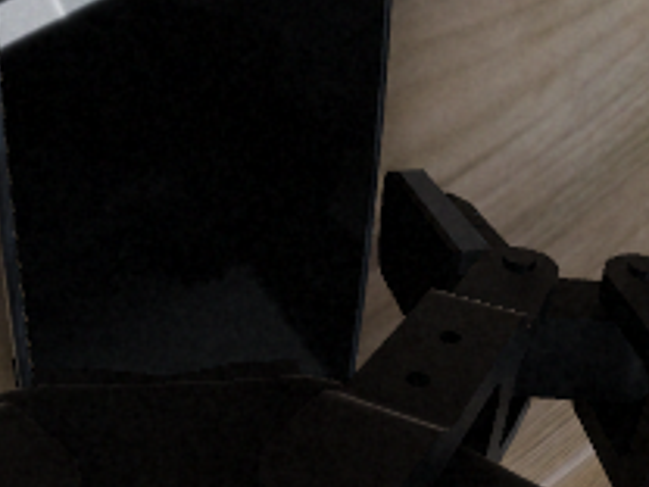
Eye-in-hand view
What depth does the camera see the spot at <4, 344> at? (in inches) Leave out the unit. 6.3
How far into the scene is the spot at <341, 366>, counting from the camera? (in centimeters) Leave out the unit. 19.0
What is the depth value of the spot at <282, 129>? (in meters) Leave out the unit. 0.151
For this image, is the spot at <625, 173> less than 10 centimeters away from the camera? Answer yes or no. no
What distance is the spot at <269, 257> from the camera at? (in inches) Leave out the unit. 6.5
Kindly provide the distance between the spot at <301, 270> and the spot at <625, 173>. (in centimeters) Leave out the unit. 11.8
